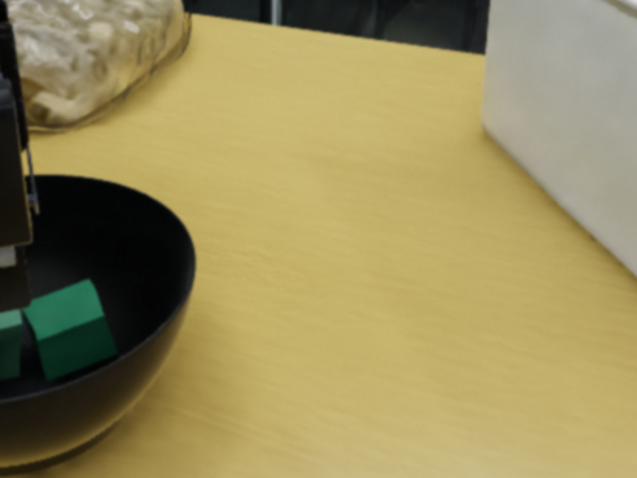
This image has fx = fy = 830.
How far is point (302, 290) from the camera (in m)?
0.473
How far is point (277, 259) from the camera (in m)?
0.499
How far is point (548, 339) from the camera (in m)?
0.439
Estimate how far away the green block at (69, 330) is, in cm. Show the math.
Real size: about 3.9 cm
Opposite edges: (55, 292), (83, 367)
Apparent size = sqrt((83 - 55)^2 + (367 - 292)^2) = 80 px
Distance = focal length * real size / apparent size = 830 * 3.9 / 80 = 40.5 cm
